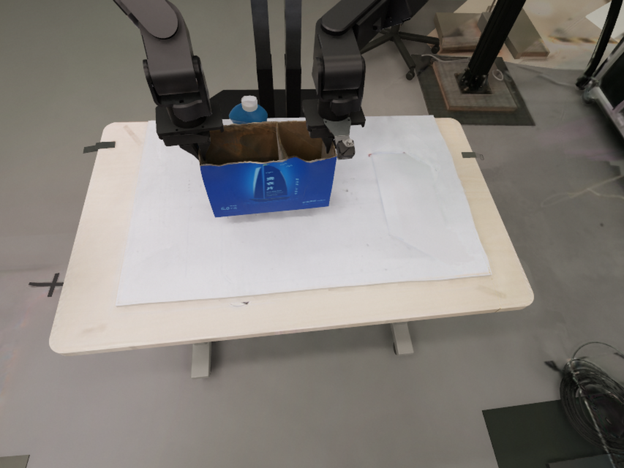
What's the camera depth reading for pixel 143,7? 0.48 m
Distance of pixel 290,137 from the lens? 0.74 m
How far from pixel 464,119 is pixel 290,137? 1.60 m
